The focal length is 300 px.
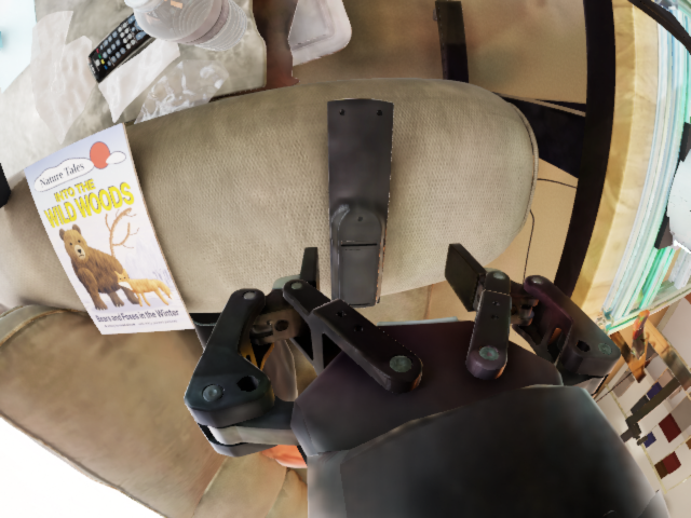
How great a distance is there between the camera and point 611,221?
27.8 cm

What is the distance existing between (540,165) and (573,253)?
2.732 ft

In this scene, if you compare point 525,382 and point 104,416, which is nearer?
point 525,382

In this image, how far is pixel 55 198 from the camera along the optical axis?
207 millimetres

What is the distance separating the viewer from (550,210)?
110.9 cm

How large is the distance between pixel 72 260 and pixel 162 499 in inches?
24.02

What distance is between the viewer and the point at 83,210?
0.22 m

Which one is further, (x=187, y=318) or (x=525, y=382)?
(x=187, y=318)

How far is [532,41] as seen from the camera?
72.7cm

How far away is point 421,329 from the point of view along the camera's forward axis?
0.317ft

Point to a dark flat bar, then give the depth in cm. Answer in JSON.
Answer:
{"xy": [358, 167], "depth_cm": 22.5}

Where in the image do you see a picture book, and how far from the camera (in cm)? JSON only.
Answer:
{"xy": [94, 241], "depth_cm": 24.0}

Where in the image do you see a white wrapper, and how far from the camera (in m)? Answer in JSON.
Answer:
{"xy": [147, 69], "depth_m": 0.264}

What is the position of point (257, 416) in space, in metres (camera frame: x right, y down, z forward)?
(-0.023, 0.042, 0.071)

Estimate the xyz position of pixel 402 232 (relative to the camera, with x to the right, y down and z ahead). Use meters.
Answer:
(0.052, -0.024, 0.276)

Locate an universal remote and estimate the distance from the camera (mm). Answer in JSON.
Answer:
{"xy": [124, 36], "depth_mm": 227}

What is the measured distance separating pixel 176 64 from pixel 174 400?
0.58 m

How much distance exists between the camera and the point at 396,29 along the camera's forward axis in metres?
0.72

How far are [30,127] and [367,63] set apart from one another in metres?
0.86

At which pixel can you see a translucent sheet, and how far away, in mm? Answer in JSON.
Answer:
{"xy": [61, 83], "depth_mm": 239}

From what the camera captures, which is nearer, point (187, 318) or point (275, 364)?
point (187, 318)

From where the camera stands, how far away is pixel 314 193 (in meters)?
0.25
